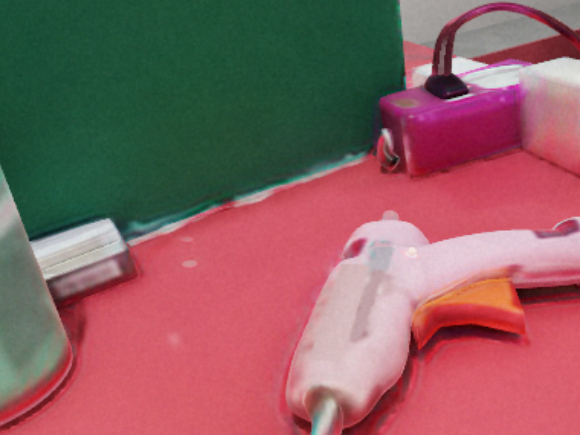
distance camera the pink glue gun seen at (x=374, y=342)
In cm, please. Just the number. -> 19.2
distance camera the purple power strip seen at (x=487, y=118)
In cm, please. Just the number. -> 34.1
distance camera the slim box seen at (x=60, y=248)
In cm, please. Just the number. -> 30.7
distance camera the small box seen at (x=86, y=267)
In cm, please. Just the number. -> 29.9
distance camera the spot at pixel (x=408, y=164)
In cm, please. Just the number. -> 34.5
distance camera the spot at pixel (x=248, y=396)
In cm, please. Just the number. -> 21.7
